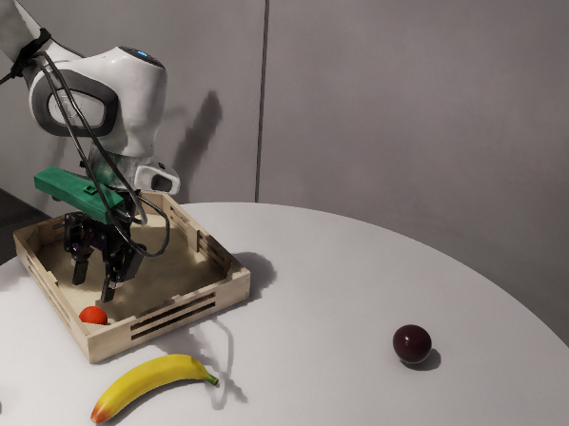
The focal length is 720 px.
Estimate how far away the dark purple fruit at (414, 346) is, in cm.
97.2
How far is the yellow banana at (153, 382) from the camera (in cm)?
101.5
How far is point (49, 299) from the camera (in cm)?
114.6
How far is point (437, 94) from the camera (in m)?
1.40
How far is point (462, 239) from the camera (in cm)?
150.6
